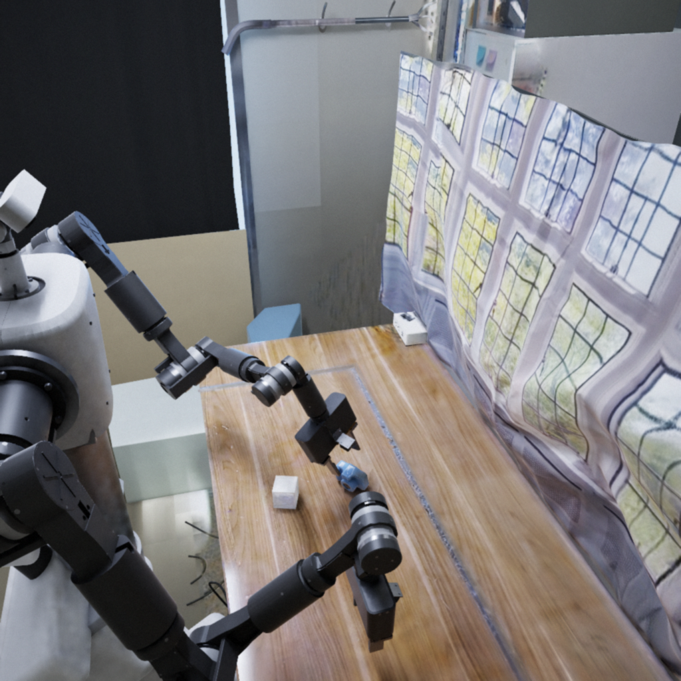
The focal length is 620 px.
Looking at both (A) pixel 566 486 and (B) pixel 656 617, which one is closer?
(B) pixel 656 617

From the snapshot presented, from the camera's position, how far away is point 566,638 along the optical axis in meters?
1.156

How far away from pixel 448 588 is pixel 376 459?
39.7cm

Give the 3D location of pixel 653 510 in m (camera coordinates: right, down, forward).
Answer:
(0.527, 0.286, 1.050)

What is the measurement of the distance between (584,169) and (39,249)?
1098mm

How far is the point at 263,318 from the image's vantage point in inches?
124.15

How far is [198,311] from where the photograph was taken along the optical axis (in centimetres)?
316.8

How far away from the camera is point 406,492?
147.1 centimetres

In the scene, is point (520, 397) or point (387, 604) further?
point (520, 397)

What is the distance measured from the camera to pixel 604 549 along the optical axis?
1.267m

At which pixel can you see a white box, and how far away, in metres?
(410, 325), 2.033 metres

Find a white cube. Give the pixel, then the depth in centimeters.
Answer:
[290,489], 141.1 centimeters

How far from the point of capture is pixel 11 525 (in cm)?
72.6

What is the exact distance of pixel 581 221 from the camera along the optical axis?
1.153 m

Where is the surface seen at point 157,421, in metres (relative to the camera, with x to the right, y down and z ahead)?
(-0.753, 0.336, 2.572)

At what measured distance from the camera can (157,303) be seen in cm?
146.4

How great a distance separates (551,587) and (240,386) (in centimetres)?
99.2

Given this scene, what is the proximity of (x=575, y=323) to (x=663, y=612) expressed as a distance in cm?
53.5
